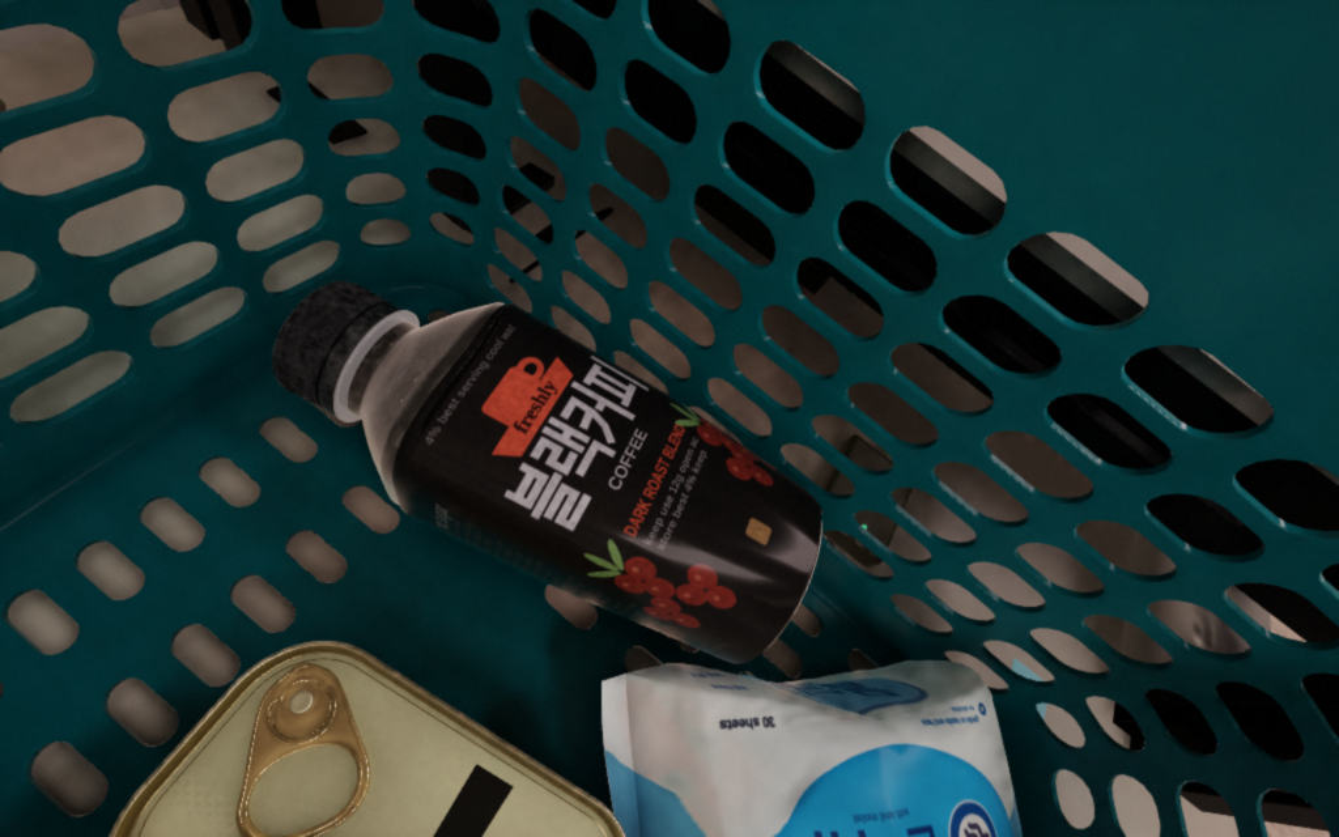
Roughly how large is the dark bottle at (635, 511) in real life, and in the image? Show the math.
True size ~ 14.6 cm
Opposite edges: (355, 347), (797, 607)
Size in the image = sqrt((797 - 355)**2 + (607 - 347)**2) = 513 px
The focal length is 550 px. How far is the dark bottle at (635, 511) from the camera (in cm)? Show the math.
Depth = focal length * true size / size in the image = 550 * 14.6 / 513 = 15.7 cm
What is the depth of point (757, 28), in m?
0.116
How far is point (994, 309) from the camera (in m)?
0.154
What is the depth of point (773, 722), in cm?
14.5
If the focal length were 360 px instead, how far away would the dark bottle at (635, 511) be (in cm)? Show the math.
Depth = focal length * true size / size in the image = 360 * 14.6 / 513 = 10.2 cm
